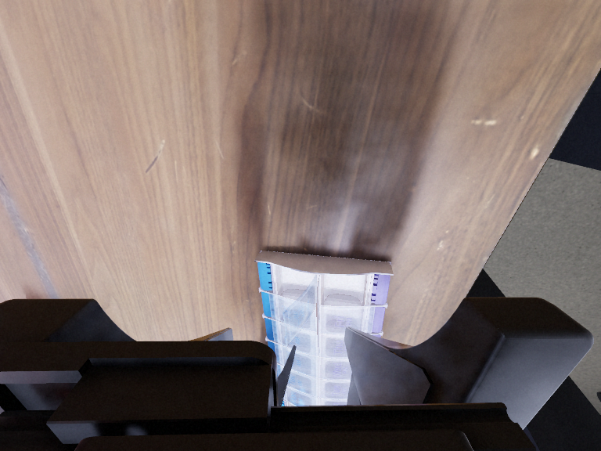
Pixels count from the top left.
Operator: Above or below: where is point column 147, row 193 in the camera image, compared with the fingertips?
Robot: Point column 147, row 193 appears above the fingertips in the camera image.
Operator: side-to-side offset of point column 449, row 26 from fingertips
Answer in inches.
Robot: 3.5 inches right.
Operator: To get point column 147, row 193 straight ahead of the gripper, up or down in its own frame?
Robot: The gripper should go up.
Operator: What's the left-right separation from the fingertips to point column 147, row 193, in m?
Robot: It comes to 0.130 metres left.
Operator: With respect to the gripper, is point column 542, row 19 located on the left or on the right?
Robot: Right.
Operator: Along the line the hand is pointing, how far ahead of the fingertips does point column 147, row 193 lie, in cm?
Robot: Something like 10.3 centimetres.
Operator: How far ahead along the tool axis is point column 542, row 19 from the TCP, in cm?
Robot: About 4.1 centimetres along the axis.
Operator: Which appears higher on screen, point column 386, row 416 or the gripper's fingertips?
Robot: In the photo, the gripper's fingertips appear higher than point column 386, row 416.
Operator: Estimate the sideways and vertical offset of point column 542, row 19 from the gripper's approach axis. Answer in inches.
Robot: Shift 5.1 inches right and 6.7 inches up.
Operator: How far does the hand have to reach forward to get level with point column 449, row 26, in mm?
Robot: 51 millimetres from the fingertips.
